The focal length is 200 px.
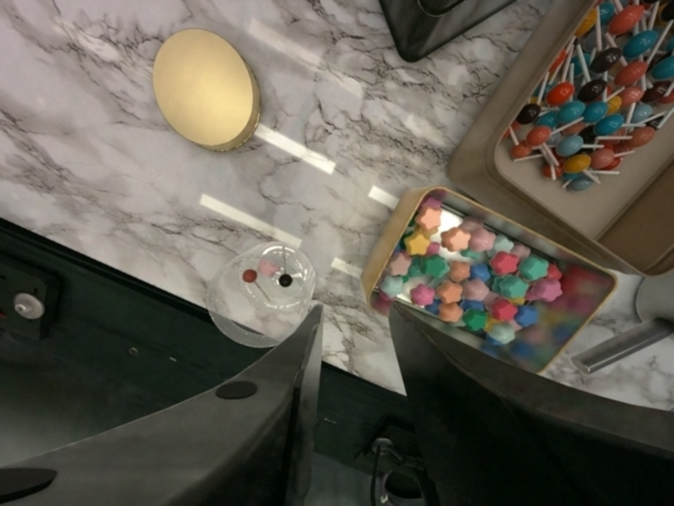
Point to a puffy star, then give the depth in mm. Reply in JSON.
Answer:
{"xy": [501, 265], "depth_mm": 182}

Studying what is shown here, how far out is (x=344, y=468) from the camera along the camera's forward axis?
11.40 inches

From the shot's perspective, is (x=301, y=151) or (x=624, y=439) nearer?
(x=624, y=439)

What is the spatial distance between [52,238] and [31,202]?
3.8 centimetres

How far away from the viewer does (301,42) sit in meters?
0.165

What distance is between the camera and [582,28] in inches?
5.52

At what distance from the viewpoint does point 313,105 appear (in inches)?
6.93

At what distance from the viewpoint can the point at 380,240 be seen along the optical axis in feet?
0.640

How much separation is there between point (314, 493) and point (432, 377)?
1.349ft

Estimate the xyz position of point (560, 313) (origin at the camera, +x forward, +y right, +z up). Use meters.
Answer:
(0.194, 0.221, -0.060)

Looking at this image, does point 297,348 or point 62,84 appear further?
point 62,84

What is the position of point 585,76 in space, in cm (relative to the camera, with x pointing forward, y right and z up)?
(15.2, 19.3, 13.7)

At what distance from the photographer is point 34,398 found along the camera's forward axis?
0.256 meters

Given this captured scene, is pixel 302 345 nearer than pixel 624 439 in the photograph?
No

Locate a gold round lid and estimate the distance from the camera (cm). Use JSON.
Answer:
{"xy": [202, 90], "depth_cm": 16.0}

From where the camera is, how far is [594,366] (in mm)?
195

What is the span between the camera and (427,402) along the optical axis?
70 mm

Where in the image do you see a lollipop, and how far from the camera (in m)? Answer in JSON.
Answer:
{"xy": [566, 113], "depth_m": 0.154}

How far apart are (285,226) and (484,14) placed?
237 mm

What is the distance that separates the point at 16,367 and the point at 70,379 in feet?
0.209
